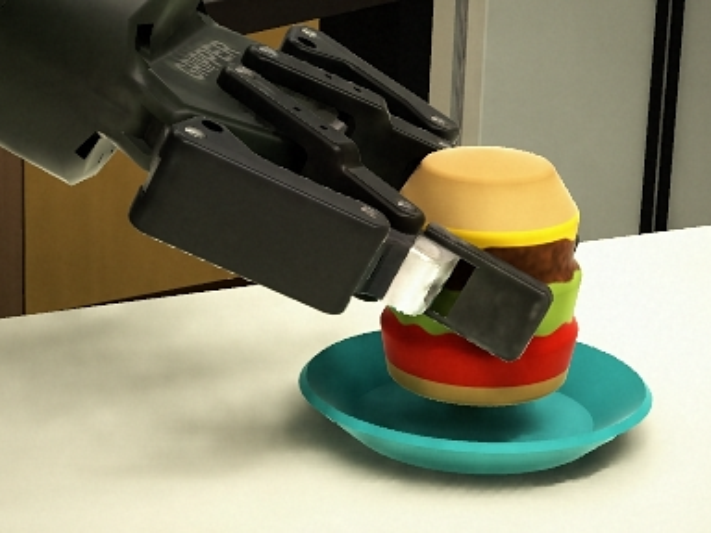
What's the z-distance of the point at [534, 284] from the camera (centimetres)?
about 60.1 cm
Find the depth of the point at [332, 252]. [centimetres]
about 57.8 cm
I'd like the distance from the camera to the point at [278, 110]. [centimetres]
about 60.7 cm
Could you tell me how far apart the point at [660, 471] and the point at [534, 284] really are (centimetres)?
about 6.4 cm
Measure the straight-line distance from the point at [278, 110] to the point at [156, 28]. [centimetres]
about 3.9 cm
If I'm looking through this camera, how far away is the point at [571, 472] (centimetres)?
about 61.9 cm
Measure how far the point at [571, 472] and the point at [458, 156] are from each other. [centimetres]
about 8.8 cm
